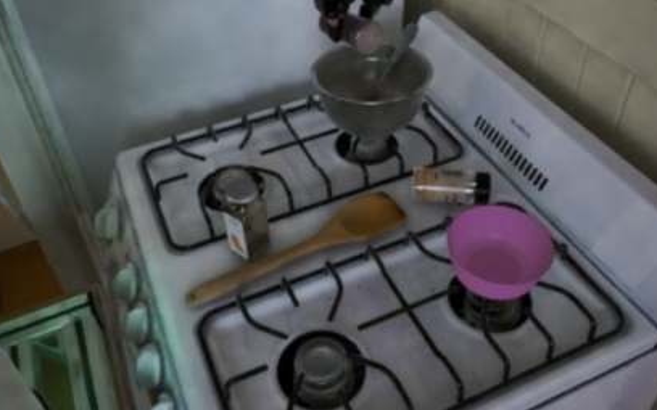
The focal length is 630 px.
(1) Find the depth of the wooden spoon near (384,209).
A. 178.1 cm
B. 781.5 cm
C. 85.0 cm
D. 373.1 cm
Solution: C
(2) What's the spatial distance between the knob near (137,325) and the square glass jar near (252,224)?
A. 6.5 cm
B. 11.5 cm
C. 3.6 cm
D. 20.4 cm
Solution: D
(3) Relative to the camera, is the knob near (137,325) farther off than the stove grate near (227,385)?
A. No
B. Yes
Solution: B
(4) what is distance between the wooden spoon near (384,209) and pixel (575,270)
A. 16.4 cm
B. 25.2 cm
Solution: B
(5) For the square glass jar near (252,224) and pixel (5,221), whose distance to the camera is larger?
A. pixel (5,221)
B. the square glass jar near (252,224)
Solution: A
